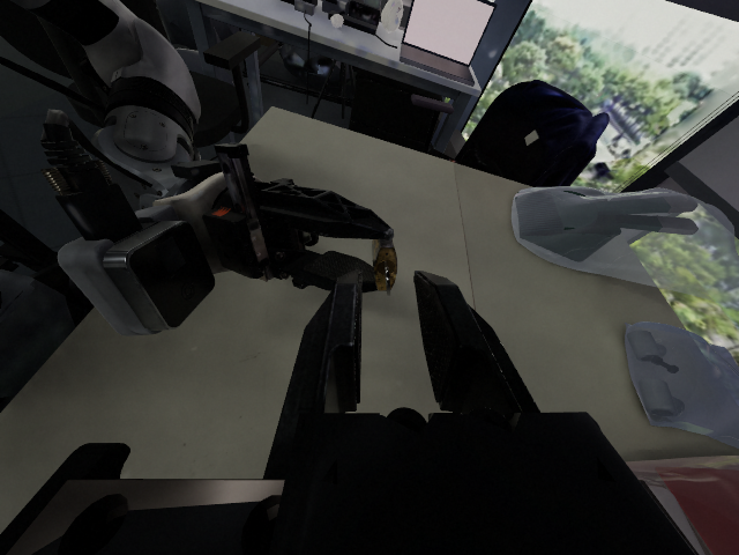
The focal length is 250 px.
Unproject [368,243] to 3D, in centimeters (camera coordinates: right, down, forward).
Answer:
(-0.1, -4.9, 35.8)

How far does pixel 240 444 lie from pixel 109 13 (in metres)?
0.378

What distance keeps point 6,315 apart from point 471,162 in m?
1.313

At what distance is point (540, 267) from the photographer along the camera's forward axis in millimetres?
419

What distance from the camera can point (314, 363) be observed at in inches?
2.42

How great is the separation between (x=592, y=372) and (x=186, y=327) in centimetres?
48.2

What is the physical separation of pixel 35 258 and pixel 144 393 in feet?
3.634

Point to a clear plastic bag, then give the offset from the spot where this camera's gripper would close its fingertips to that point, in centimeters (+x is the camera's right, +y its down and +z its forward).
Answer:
[652,222], offset (43.0, -8.4, 27.4)

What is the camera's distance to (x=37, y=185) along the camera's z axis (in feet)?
3.694

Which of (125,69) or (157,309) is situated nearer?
(157,309)

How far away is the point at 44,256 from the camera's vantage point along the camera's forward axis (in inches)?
33.21

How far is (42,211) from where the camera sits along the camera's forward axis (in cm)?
106.6

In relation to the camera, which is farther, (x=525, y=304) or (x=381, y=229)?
(x=525, y=304)

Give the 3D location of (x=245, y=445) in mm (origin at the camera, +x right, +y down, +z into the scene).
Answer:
(-101, 137, 202)

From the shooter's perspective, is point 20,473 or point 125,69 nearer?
point 20,473

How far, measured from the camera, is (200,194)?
142 millimetres

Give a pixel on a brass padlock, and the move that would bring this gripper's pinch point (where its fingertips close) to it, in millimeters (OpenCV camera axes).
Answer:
(382,254), offset (-2, -9, 3)

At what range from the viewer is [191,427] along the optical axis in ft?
0.659

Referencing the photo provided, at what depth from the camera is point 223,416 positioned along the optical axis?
0.687 ft
